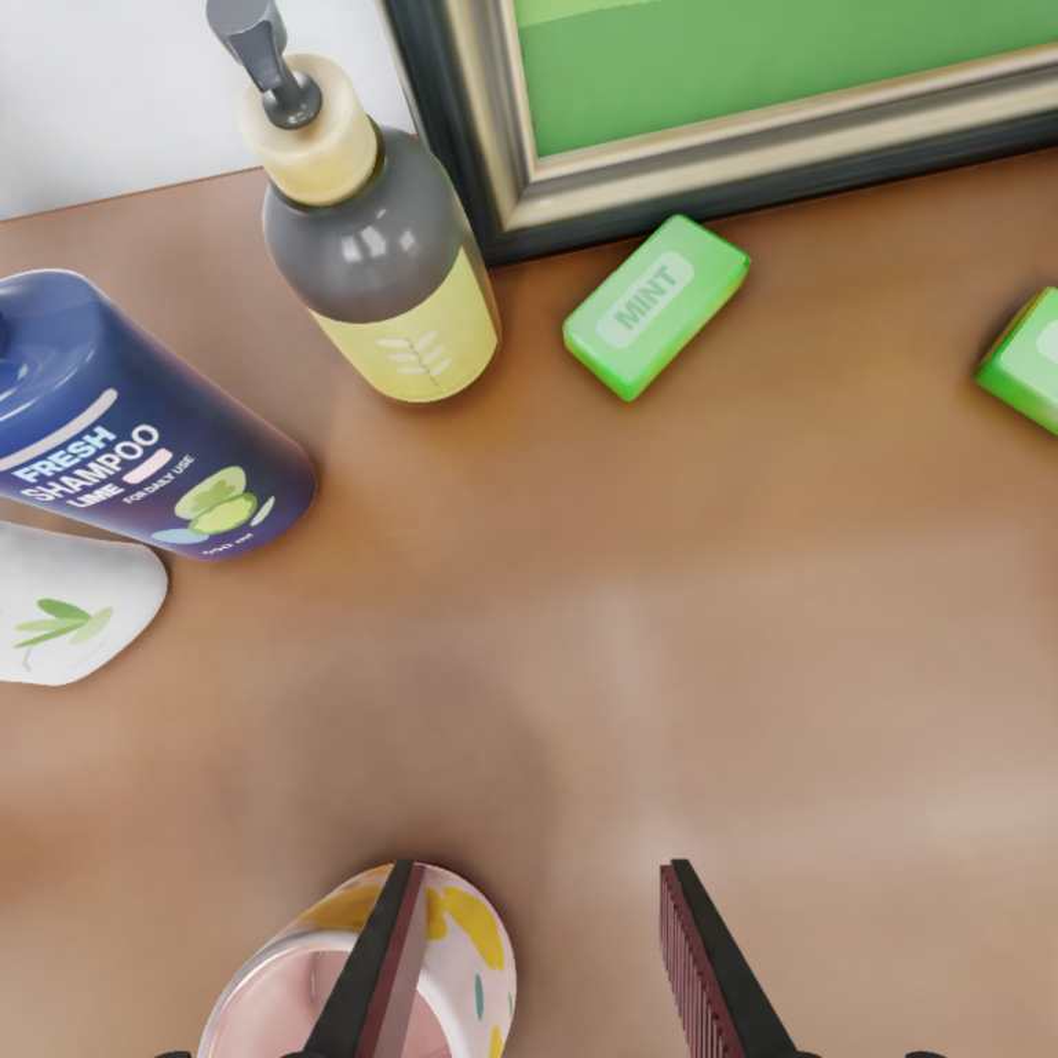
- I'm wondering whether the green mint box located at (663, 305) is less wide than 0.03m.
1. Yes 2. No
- 2
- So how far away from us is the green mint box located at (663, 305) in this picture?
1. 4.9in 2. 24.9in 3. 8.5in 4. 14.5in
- 4
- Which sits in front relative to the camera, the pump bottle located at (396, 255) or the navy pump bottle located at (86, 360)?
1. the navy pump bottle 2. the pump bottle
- 1
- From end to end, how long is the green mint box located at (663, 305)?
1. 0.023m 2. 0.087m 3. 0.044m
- 2
